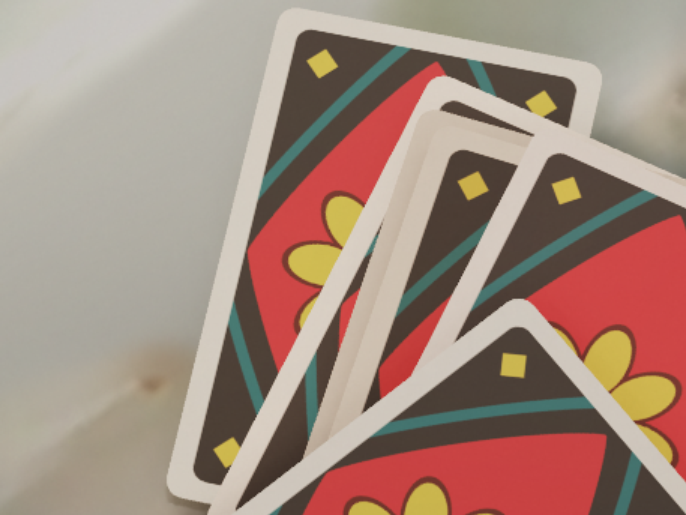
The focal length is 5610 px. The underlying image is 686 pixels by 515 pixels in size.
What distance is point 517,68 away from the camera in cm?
91.1

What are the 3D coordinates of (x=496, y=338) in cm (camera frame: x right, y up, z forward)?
(2.4, -1.3, 88.9)

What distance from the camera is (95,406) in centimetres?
89.6

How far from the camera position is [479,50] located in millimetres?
912

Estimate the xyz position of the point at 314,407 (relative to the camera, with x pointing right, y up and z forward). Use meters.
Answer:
(-0.005, -0.024, 0.893)

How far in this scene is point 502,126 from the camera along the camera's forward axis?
0.91m

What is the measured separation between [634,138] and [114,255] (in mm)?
86

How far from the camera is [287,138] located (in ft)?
2.98

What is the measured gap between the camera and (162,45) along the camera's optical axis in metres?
0.92

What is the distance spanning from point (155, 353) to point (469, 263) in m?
0.05

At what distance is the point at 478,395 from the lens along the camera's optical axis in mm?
886

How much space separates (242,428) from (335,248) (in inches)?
1.32

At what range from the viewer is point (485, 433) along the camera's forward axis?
884 millimetres

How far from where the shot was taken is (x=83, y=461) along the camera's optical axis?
2.931 feet

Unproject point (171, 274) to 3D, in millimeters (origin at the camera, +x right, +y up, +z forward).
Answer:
(-28, -3, 903)

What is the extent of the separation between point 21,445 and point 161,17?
3.00 inches

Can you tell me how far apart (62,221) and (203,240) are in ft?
0.08
